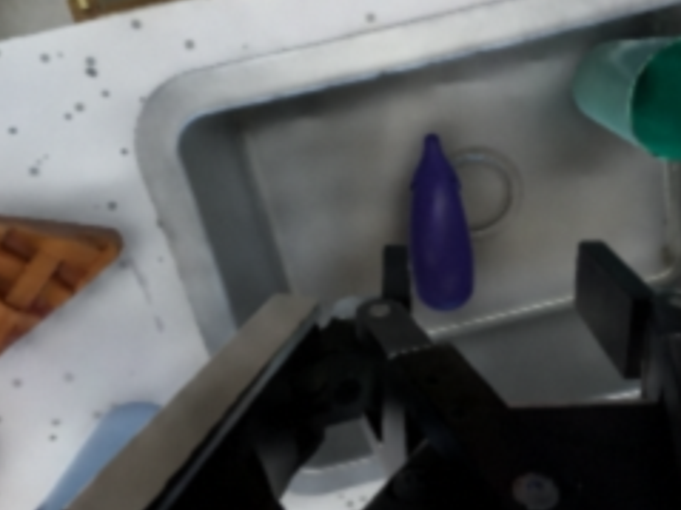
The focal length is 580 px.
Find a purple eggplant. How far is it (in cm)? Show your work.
Pixel: (437, 235)
Opposite edges: (443, 151), (443, 309)
Size in the image = 309 − 151 = 158 px
True size ≈ 7.6 cm
Distance from the camera = focal length × true size / size in the image = 580 × 7.6 / 158 = 27.9 cm
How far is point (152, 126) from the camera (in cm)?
19.9
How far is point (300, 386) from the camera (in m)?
0.112
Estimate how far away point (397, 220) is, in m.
0.294
